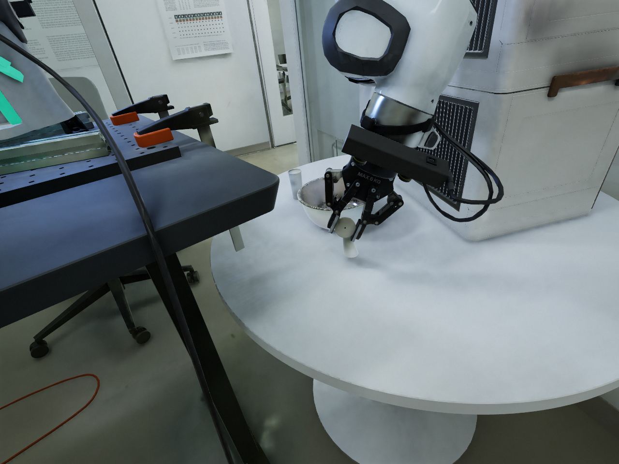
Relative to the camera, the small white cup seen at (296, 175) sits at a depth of 79.9 cm.
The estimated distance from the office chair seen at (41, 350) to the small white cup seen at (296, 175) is 146.6 cm.
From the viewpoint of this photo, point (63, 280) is 19.2 cm away.
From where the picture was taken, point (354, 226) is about 51.8 cm away.
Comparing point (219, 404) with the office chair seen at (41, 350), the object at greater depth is the office chair seen at (41, 350).
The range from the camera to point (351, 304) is 49.5 cm.
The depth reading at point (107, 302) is 165.6 cm.
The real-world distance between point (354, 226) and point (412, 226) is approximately 21.3 cm.
